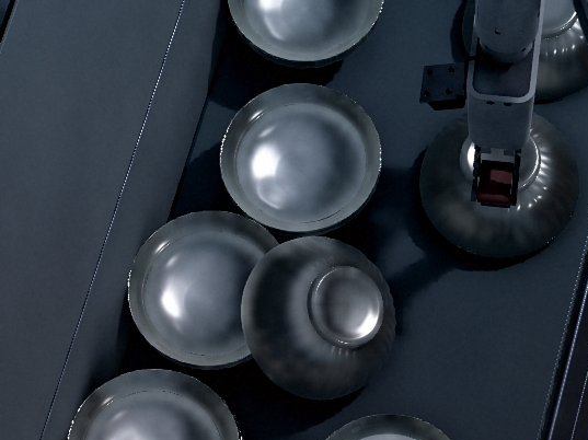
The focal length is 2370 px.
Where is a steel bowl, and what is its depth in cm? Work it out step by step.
Position in the image: (302, 340)
Edges: (281, 243), (355, 390)
Apparent span = sqrt((355 - 281)^2 + (390 - 243)^2) = 165 px
Physical span: about 11.5 cm
Distance from the camera = focal length * physical span / apparent span = 2370 * 11.5 / 165 = 165.2 cm
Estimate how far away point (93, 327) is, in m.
1.610
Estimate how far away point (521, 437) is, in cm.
167.0
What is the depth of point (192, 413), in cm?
163.4
